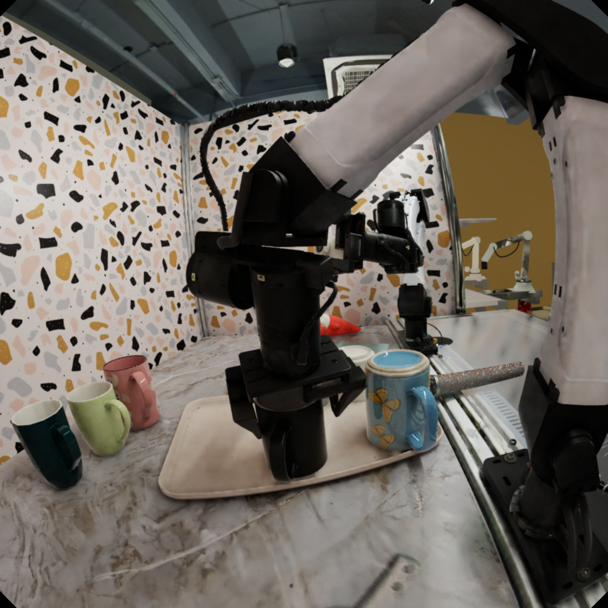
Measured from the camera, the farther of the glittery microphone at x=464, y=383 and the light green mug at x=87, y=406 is the glittery microphone.
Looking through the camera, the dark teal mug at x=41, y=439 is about 21.9cm away.
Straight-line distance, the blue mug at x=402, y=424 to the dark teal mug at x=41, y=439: 45.2cm.
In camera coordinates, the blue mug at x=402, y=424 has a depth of 31.7cm.
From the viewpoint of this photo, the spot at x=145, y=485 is 28.3cm away.
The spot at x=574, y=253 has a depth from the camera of 11.9cm.
